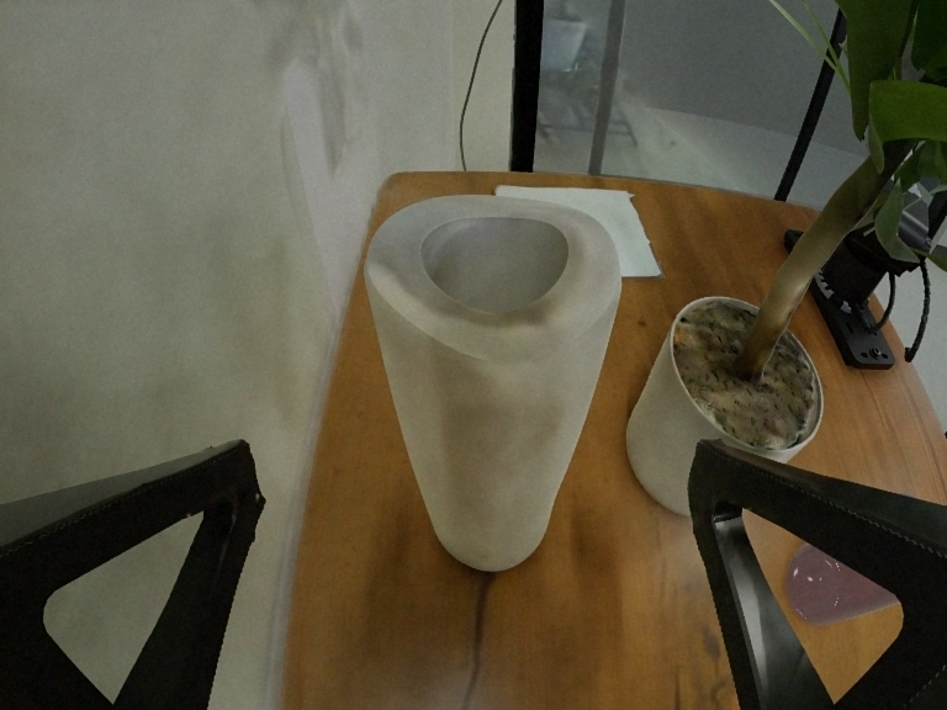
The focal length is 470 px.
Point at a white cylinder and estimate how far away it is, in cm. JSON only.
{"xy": [509, 407], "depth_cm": 12.9}
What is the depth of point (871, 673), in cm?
3.2
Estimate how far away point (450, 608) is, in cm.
25.4
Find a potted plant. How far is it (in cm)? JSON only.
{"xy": [763, 370], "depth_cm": 23.5}
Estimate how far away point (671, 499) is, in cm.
27.6
